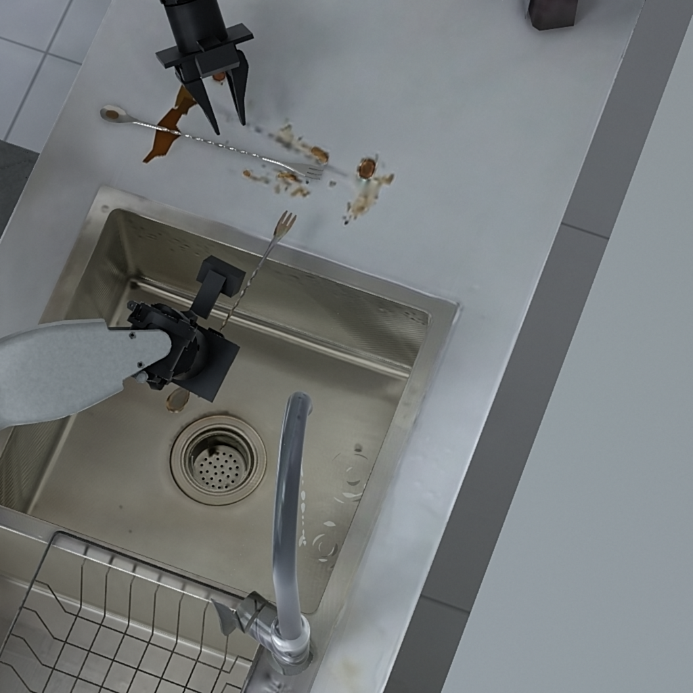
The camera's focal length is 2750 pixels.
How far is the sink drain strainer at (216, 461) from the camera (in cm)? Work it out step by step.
Physical size: about 7.2 cm
Edges: (190, 475), (246, 447)
Size in pixels = sqrt((246 - 190)^2 + (475 - 447)^2) = 63 px
Depth = focal length * physical size / size in pixels = 2750 * 7.2 / 63 = 314.3 cm
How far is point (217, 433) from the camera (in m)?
3.161
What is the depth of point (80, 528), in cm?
310.9
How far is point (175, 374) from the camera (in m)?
2.789
